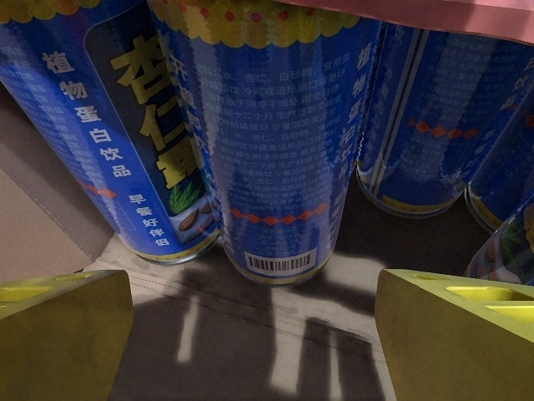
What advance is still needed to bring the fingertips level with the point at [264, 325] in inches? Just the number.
2.0
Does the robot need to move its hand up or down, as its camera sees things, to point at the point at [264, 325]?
down
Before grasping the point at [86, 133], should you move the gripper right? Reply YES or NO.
NO
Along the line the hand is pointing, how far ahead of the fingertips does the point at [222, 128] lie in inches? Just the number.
0.4
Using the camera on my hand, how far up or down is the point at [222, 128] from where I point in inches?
1.5 up
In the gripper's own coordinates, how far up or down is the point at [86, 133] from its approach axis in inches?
1.3 up
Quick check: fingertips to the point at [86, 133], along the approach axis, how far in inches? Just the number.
0.9
